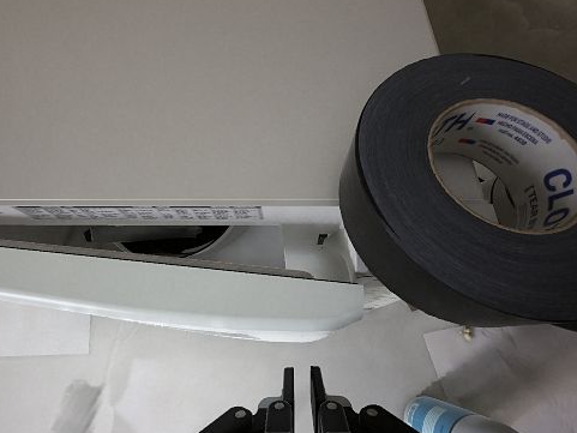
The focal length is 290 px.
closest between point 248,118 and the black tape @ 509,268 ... the black tape @ 509,268
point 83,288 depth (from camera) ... 6.8 inches
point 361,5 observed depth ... 11.0 inches
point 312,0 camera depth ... 11.2 inches
